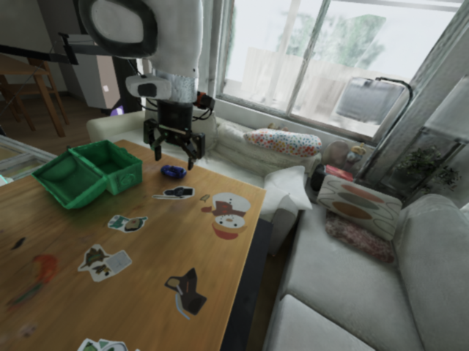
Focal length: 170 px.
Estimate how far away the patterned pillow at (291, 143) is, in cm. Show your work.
Actual size ≈ 67.8 cm
Edge pixels: (243, 137), (320, 147)
Size in pixels = √((320 - 243)² + (147 - 137)²) = 78 px
Depth = focal length × actual size / size in pixels = 170 × 67.8 / 78 = 147.8 cm
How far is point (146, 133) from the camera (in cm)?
41.0
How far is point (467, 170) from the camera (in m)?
1.138
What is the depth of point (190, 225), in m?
0.350
